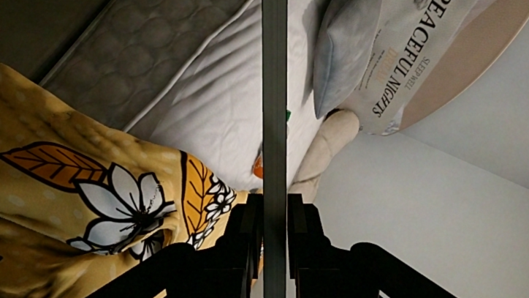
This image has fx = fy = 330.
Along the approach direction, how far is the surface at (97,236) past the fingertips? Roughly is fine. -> Still 24 centimeters.
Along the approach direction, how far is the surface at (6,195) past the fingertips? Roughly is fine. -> Still 24 centimeters.
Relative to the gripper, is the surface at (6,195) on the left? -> Yep.
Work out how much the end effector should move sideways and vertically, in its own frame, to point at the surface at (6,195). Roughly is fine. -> It's 34 centimeters to the left and 11 centimeters down.
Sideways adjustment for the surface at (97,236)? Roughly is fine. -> 24 centimeters to the left, roughly.
